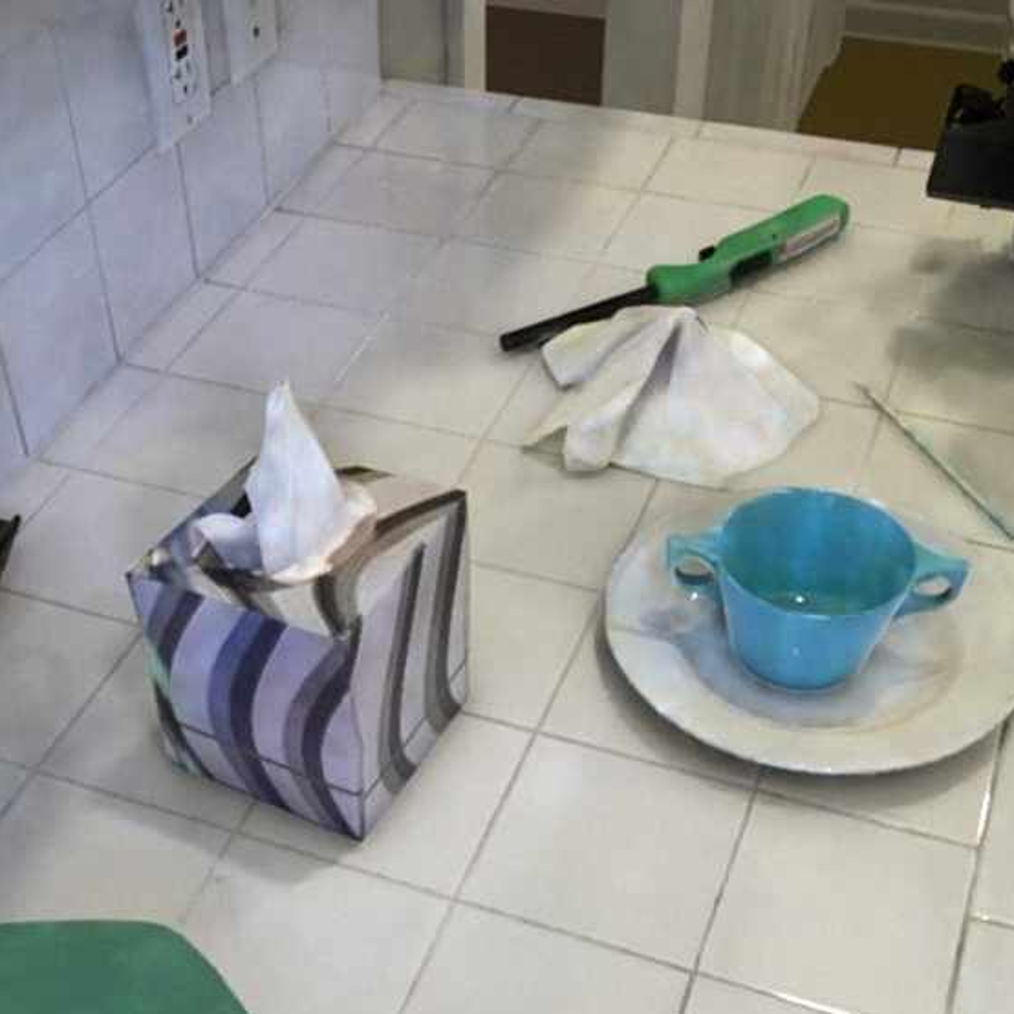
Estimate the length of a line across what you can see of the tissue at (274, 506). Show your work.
True size ≈ 6.9 cm
Endpoints: (239, 567), (316, 435)
Size in pixels = √((316 − 239)² + (567 − 435)²) = 153 px
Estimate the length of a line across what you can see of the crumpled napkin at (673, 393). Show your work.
True size ≈ 16.3 cm
Endpoints: (556, 379), (818, 412)
Size in pixels = √((818 − 556)² + (412 − 379)²) = 264 px
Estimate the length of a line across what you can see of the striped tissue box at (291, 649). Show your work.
True size ≈ 15.6 cm
Endpoints: (145, 649), (468, 649)
Size in pixels = 468 − 145 = 323 px
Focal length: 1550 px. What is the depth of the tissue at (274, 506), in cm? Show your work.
Distance from the camera = focal length × true size / size in pixels = 1550 × 6.9 / 153 = 69.9 cm
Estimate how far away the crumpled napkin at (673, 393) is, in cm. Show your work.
Distance from the camera = focal length × true size / size in pixels = 1550 × 16.3 / 264 = 95.7 cm
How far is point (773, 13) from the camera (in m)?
2.49
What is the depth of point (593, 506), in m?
0.90
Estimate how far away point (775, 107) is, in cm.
258.9
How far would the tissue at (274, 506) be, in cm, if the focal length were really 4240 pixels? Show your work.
Distance from the camera = focal length × true size / size in pixels = 4240 × 6.9 / 153 = 191.2 cm
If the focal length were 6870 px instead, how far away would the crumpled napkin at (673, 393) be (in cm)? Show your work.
Distance from the camera = focal length × true size / size in pixels = 6870 × 16.3 / 264 = 424.2 cm
